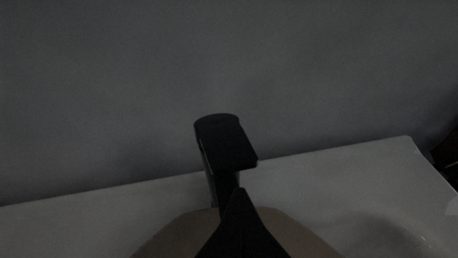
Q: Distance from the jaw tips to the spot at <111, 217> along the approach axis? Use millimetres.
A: 138 millimeters
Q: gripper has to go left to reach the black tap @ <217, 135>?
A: yes
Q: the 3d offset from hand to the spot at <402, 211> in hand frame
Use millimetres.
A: right 245 millimeters, then down 174 millimeters, then forward 148 millimeters
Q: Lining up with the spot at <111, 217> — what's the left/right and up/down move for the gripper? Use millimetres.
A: left 186 millimeters, then down 189 millimeters
